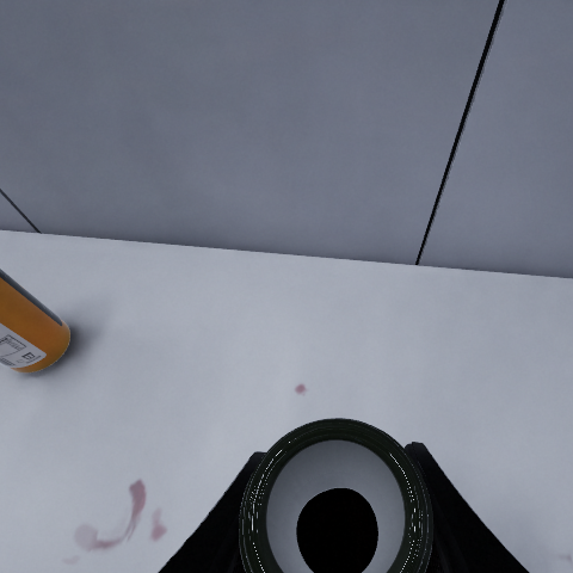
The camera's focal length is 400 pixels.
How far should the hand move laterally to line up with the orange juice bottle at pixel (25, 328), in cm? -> To be in line with the orange juice bottle at pixel (25, 328), the fingertips should slide 23.8 centimetres to the left.
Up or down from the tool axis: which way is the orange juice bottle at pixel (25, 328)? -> For pointing at the orange juice bottle at pixel (25, 328), the required vertical shift in the end effector's frame is down.
